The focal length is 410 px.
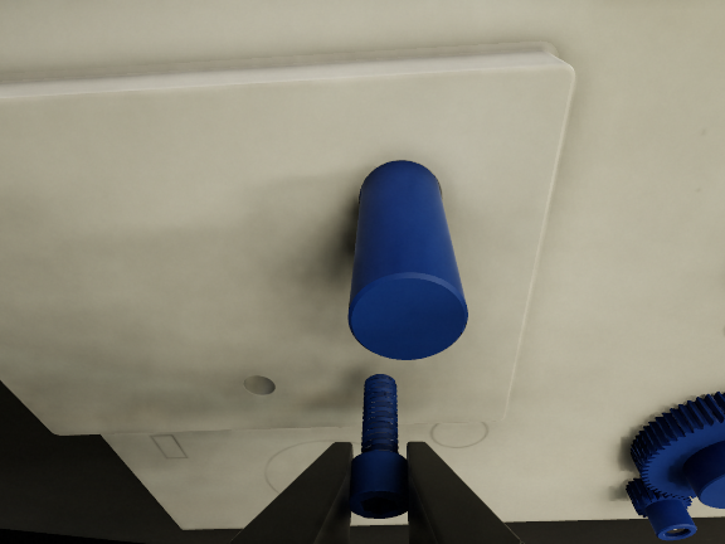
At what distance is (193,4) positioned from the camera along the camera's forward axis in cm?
7.7

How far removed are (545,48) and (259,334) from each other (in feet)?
0.30

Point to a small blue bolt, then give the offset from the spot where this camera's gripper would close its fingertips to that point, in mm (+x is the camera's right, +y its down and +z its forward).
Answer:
[370,487], offset (-3, 1, -12)

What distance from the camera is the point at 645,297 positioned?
11.3cm

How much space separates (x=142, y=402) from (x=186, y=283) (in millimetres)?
54

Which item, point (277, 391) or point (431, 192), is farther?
point (277, 391)

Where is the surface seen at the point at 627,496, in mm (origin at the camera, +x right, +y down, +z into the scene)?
(125, 106, 186)

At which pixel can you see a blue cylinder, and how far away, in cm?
(404, 252), 5.4 cm

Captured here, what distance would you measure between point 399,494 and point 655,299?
93 mm

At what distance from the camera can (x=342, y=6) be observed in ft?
0.25

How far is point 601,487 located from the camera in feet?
0.60

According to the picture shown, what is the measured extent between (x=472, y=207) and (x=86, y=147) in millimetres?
76

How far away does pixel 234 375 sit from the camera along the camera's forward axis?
12.0 centimetres

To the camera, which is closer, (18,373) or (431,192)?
(431,192)

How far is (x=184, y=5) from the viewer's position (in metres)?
0.08

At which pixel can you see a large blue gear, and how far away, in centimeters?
(680, 452), 14.4 centimeters

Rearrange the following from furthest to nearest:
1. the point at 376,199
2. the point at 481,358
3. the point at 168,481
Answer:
the point at 168,481 → the point at 481,358 → the point at 376,199

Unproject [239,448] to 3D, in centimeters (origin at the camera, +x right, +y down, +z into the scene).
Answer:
(-5.0, 7.2, 17.1)

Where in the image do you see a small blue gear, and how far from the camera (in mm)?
[662, 505], 164 mm

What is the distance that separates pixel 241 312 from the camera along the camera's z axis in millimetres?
105

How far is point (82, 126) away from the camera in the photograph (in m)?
0.08
